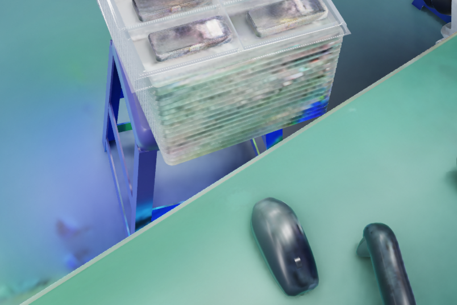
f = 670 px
How wide is the black mouse at (277, 252) from the gripper's point of view?
A. 5.6 centimeters
B. 8.0 centimeters
=> A
depth from camera for the black barcode scanner at (381, 247)
A. 738.9 centimeters
B. 71.3 centimeters
C. 155.4 centimeters
D. 338.9 centimeters
=> B
